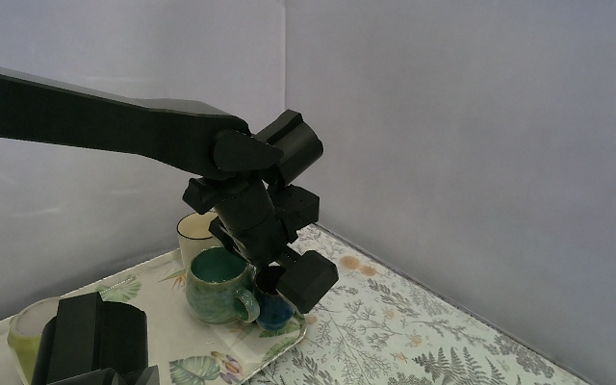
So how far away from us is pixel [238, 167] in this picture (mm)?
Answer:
The depth is 295 millimeters.
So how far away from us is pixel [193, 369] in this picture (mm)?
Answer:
The depth is 466 millimeters.
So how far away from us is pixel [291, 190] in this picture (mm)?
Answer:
The depth is 439 millimeters.
